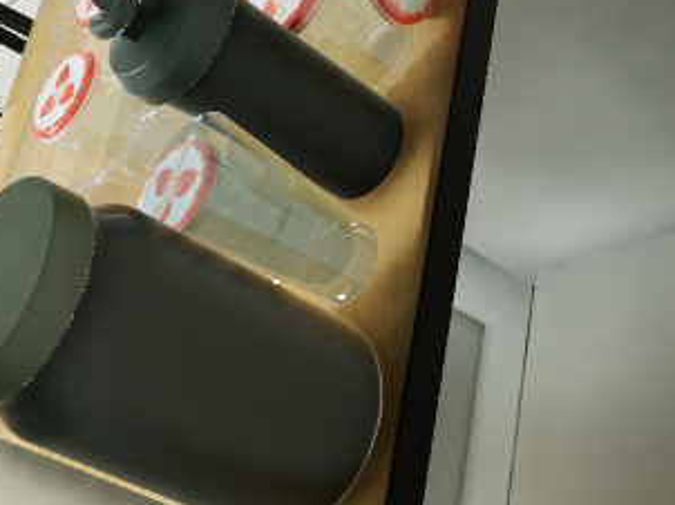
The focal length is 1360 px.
Find the true width of the dark tub at (173,345). (Unit: cm) Number only.
=> 13
What's the z-distance of the dark tub at (173,345) from the camera? (Unit: cm) Number only.
=> 69
